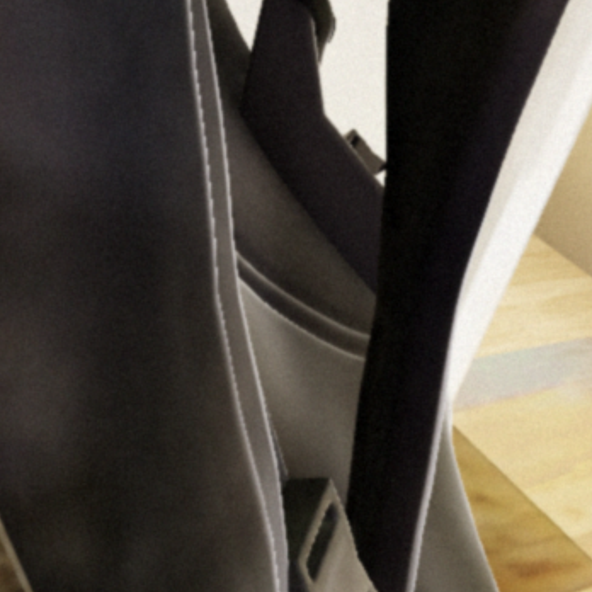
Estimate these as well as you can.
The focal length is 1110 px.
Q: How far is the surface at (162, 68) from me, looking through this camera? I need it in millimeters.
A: 99 mm
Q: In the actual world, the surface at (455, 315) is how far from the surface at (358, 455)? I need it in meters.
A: 0.047 m
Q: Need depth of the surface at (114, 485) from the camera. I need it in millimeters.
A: 109 mm
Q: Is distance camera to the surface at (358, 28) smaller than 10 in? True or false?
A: False
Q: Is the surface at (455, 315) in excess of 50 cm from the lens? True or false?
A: False
